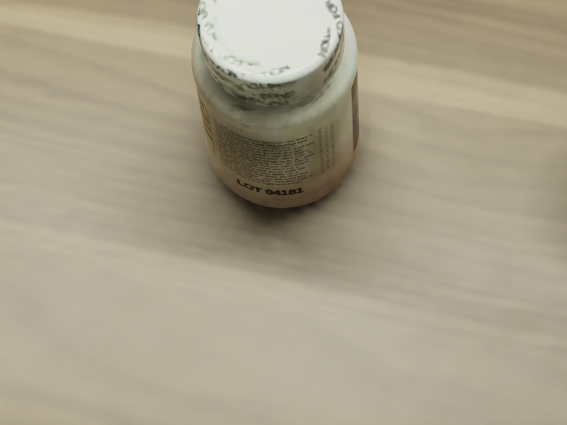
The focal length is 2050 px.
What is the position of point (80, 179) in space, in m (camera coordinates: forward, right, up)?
(0.619, -0.062, 0.010)

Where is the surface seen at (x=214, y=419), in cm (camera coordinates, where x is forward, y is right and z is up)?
(59.1, -2.0, -6.0)

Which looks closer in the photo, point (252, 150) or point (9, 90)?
point (252, 150)

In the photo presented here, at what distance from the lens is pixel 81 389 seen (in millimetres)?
595

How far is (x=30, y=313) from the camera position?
1.983ft

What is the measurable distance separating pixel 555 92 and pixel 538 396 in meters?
0.096

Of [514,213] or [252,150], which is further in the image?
[514,213]

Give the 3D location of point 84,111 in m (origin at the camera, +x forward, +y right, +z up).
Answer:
(0.627, -0.061, 0.031)

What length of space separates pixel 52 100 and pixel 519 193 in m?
0.145

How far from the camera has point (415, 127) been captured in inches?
24.44

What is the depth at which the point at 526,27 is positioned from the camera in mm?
631

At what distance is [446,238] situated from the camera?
0.608 m

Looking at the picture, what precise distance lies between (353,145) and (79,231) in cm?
8.6

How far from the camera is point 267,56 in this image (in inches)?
21.21

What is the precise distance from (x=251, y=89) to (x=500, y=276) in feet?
0.352

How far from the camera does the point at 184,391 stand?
59.4 centimetres

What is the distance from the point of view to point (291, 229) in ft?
2.003

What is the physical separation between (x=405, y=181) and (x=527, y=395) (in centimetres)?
7.5

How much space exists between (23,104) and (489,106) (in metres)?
0.143

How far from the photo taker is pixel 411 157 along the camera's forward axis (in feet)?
2.025
